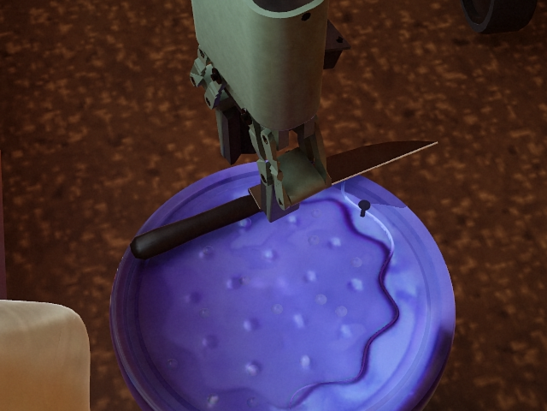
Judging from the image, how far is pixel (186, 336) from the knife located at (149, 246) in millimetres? Approx. 67 mm
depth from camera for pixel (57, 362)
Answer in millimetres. Approx. 313 mm
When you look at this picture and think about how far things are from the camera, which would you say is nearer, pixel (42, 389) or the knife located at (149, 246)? Pixel (42, 389)
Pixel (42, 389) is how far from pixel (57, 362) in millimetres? Approx. 10 mm
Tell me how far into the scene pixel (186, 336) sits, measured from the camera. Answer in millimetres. Approx. 703 mm
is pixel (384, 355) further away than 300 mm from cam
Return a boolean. True
